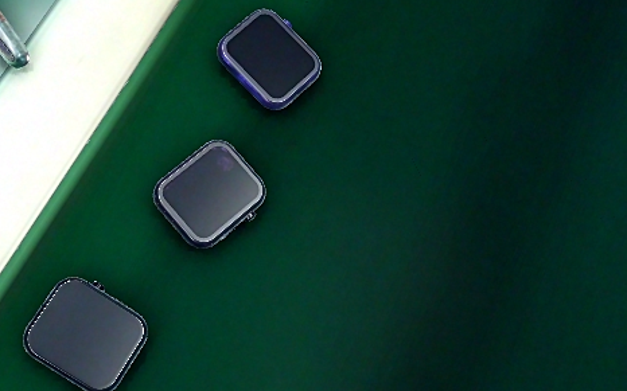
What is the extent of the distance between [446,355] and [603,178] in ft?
0.448

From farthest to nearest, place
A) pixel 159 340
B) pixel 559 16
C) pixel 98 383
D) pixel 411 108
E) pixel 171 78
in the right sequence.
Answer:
pixel 559 16 → pixel 411 108 → pixel 171 78 → pixel 159 340 → pixel 98 383

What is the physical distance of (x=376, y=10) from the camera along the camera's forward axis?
0.457m

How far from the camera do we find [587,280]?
1.471 feet

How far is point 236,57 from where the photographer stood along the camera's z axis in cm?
41.4

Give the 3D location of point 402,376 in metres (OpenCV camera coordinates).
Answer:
(0.043, 0.087, 0.409)

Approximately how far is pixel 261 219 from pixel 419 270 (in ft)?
0.273

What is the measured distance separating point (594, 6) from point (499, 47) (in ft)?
0.228

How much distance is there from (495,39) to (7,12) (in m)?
0.259

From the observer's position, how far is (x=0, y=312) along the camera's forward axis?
0.368 metres

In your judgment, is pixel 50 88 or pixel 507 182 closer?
pixel 50 88

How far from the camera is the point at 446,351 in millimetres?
418

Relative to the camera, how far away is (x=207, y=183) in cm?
39.4

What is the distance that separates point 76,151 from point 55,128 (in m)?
0.015

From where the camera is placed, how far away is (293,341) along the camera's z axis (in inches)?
15.73

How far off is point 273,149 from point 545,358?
0.563ft

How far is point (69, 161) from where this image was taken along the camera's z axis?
1.279 ft

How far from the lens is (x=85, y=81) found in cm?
40.1

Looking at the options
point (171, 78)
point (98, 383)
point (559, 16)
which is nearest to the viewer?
point (98, 383)

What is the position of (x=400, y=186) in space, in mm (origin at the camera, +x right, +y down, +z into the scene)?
(44, -5, 434)

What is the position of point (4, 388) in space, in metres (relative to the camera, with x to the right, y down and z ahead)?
(-0.134, 0.084, 0.361)

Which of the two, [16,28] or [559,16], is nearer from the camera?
[16,28]

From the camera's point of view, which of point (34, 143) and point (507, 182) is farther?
point (507, 182)
